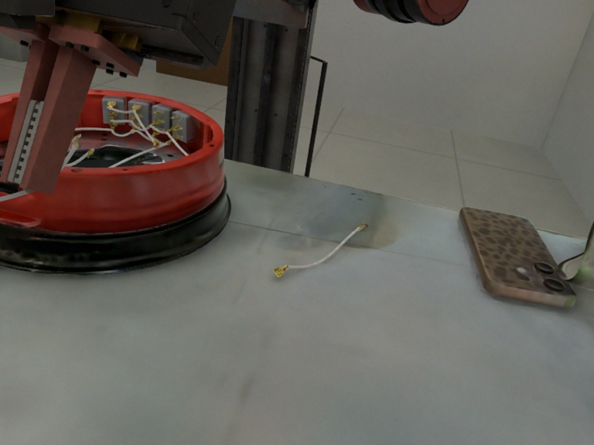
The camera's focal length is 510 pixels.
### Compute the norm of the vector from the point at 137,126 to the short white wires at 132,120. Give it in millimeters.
9

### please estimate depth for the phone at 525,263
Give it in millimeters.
447

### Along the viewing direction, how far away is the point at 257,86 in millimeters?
962

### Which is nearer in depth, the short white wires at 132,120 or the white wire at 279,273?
white wire

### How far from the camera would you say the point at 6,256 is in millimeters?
359

